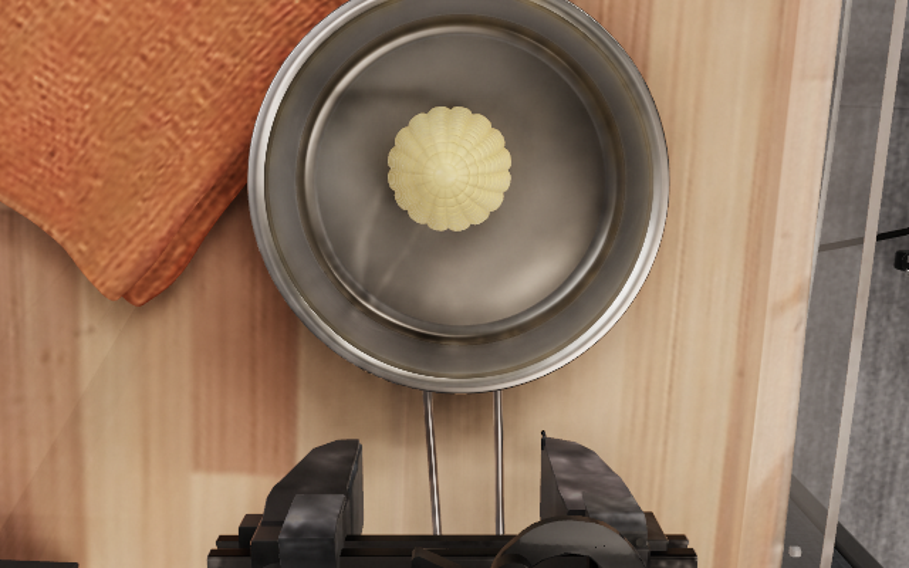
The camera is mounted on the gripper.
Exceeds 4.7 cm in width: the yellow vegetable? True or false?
false
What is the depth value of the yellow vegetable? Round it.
approximately 18 cm
